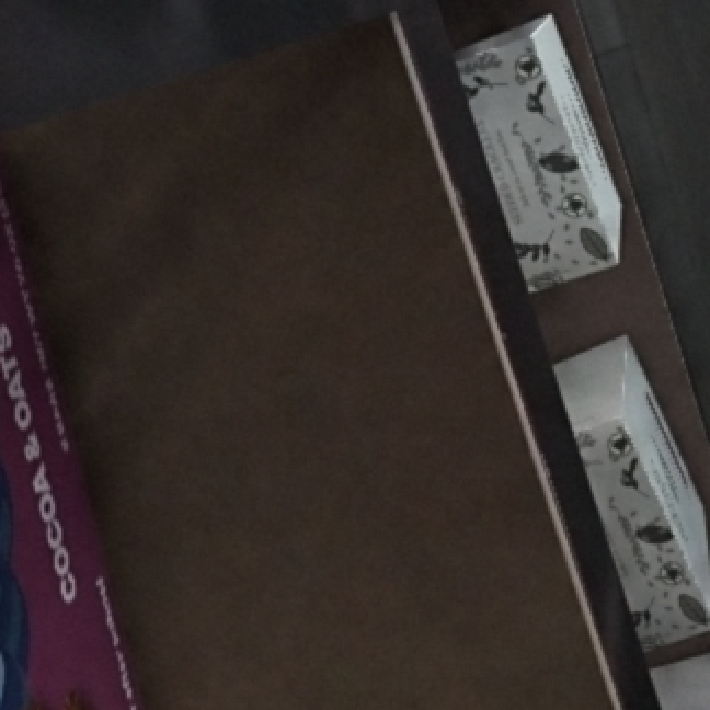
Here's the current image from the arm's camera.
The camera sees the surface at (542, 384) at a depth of 354 millimeters.
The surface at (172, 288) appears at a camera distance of 317 millimeters.
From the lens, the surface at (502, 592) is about 321 millimeters away.
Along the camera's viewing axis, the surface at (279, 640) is 333 millimeters out.
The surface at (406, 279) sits 309 millimeters from the camera.
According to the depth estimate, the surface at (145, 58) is 147 millimeters from the camera.
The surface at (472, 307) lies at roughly 308 millimeters from the camera.
